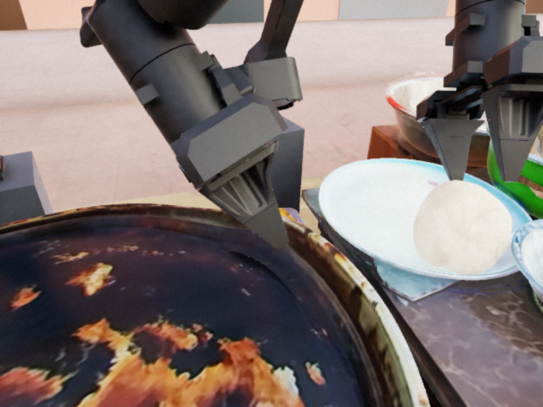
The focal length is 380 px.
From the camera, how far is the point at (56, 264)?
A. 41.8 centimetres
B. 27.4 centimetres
A
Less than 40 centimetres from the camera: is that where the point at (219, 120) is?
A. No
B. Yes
B
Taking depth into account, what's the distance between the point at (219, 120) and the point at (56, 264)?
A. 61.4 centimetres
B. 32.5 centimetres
B
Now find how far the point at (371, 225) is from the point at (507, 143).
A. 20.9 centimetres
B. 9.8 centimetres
A
